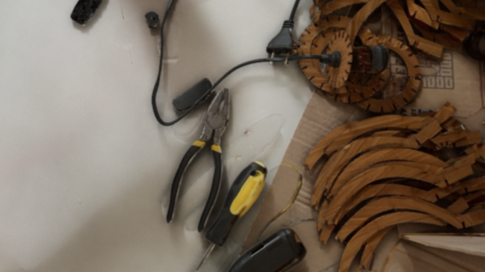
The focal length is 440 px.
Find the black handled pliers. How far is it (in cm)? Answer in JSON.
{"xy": [218, 122], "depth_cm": 47.8}
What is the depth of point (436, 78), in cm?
49.8
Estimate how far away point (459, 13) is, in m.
0.50
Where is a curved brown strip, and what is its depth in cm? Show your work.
Position in the image: (320, 146)
Opposite edges: (304, 165), (348, 122)
Span in the image = sqrt((348 - 304)^2 + (165 - 122)^2) = 62 px
Actual span: about 6.9 cm
Distance from the camera = focal length * actual span / span in the image = 440 * 6.9 / 62 = 49.0 cm
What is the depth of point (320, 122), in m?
0.49
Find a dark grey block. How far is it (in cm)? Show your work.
Position in the image: (185, 100)
Opposite edges: (174, 108), (211, 82)
Span in the image = sqrt((211 - 174)^2 + (108 - 82)^2) = 45 px
Actual span: about 5.0 cm
Distance from the camera = focal length * actual span / span in the image = 440 * 5.0 / 45 = 48.9 cm
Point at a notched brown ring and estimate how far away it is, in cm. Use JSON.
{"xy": [411, 63], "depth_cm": 49.4}
